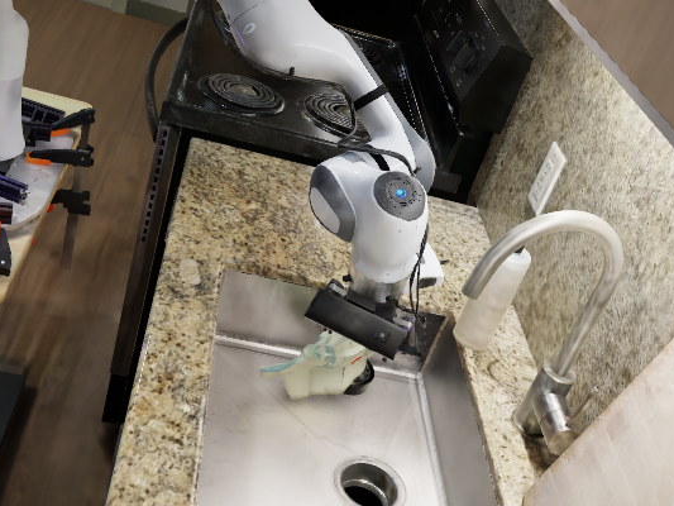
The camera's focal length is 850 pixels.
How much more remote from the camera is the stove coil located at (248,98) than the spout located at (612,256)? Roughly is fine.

2 feet

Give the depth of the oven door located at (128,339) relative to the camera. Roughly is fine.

6 feet

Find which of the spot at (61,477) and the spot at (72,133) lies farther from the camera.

the spot at (61,477)

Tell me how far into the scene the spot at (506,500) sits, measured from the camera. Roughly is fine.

4 feet

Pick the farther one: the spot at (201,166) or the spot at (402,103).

the spot at (402,103)

